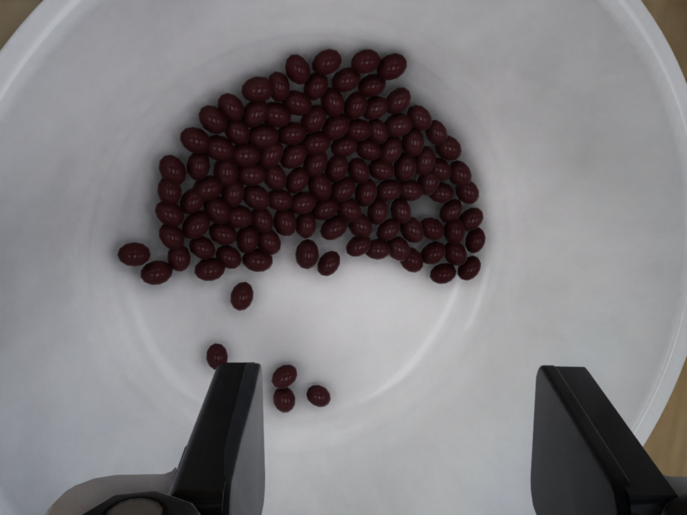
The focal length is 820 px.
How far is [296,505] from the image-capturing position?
0.197 meters

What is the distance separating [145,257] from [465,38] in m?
0.084

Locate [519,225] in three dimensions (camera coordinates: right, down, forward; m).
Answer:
(0.044, -0.008, 0.206)

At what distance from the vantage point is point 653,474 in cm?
8.5

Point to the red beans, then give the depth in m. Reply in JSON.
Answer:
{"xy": [367, 85], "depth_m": 0.184}

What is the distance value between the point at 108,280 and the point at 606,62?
115 mm

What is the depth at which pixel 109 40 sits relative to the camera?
0.138 m

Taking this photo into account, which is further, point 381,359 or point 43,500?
point 381,359

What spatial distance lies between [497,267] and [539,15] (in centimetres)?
7.0

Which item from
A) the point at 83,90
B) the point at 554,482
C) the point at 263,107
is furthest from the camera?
the point at 263,107

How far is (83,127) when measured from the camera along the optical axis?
153 millimetres

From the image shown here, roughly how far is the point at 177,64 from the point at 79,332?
0.060m

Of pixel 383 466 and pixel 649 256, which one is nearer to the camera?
pixel 649 256

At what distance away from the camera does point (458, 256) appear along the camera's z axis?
20.4cm

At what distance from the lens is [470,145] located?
20.0 centimetres

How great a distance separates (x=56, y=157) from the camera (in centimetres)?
15.0

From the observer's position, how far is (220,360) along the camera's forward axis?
0.193 meters

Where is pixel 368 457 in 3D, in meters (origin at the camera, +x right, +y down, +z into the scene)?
(0.006, 0.051, 0.209)
